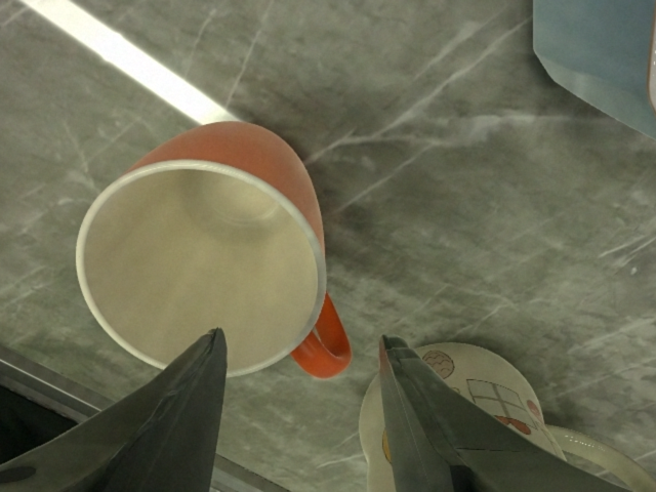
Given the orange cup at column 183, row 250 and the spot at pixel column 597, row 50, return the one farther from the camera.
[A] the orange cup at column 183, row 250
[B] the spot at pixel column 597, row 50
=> [A]
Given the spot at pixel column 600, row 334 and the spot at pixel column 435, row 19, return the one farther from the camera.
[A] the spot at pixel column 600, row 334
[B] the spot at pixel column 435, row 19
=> [A]
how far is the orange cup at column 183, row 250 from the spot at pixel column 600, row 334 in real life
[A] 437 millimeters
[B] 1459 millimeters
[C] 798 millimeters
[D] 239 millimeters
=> [D]
